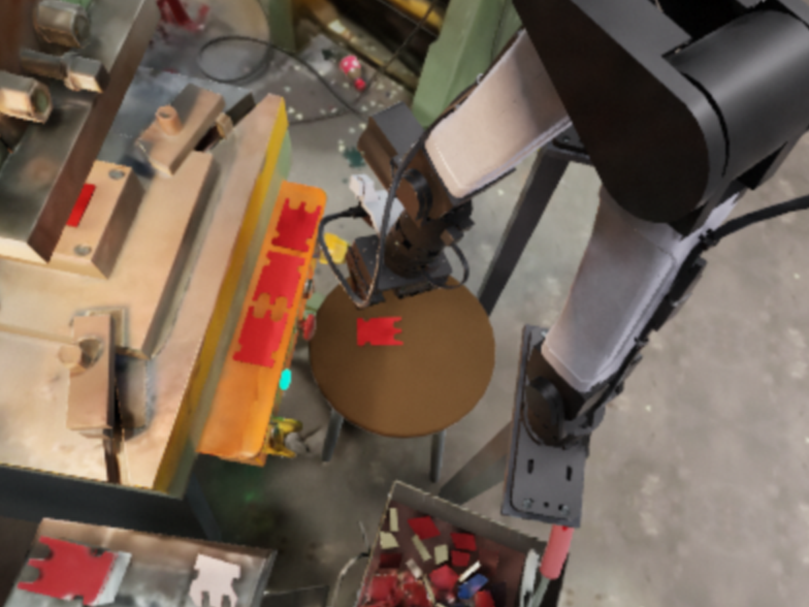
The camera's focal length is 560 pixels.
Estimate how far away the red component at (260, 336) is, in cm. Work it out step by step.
Physical size: about 7.3 cm
Endpoints: (252, 364), (268, 310)
Apparent size = sqrt((268 - 252)^2 + (364 - 310)^2) = 56 px
Depth = focal length * physical size / apparent size = 560 * 7.3 / 56 = 73.0 cm
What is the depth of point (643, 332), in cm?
38.1
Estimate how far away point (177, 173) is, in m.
0.62
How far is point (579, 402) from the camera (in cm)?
44.8
